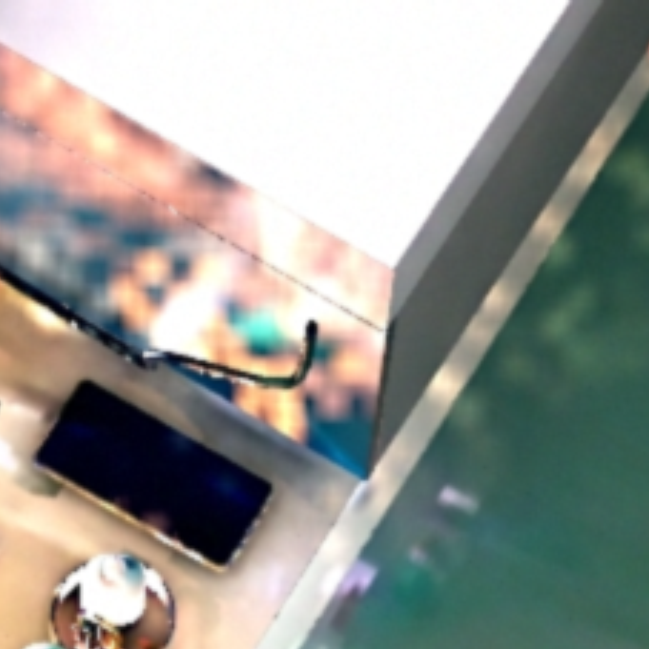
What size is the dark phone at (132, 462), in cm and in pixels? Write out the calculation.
True size ≈ 15.9 cm
Edges: (54, 418), (253, 531)
Apparent size = sqrt((253 - 54)^2 + (531 - 418)^2) = 229 px
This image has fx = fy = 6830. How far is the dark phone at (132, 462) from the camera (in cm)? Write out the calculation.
Depth = focal length * true size / apparent size = 6830 * 15.9 / 229 = 474.2 cm
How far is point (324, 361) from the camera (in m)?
4.564
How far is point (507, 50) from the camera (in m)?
4.410
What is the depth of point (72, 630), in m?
4.685
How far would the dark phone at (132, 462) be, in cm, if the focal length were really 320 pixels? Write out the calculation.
Depth = focal length * true size / apparent size = 320 * 15.9 / 229 = 22.2 cm
